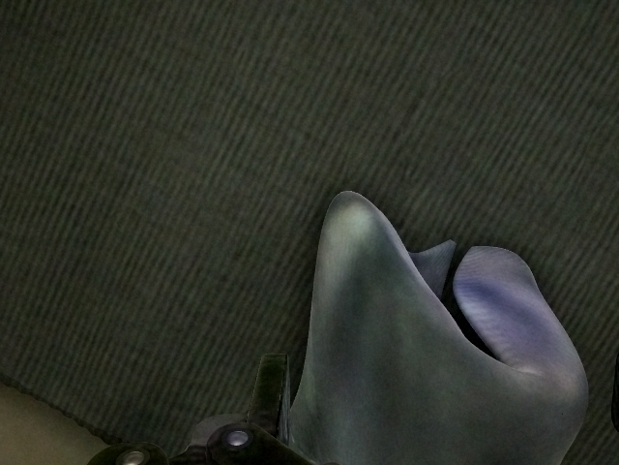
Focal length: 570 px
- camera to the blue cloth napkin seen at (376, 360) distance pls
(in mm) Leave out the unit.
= 166
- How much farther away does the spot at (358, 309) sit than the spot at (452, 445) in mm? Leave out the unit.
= 23
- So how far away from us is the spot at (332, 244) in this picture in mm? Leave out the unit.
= 175
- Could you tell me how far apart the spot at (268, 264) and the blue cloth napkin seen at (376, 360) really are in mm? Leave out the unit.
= 54
